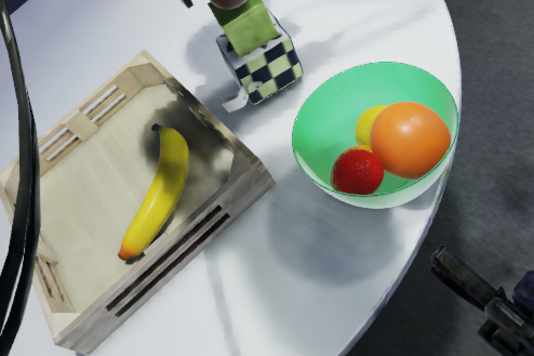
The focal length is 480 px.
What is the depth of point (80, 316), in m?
0.496
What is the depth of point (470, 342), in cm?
104.9
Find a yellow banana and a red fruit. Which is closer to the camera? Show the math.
Yellow banana: at (169, 162), depth ≈ 58.1 cm
Red fruit: at (350, 172), depth ≈ 41.9 cm
Depths: 41.9 < 58.1
Closer: red fruit
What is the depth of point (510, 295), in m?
1.067
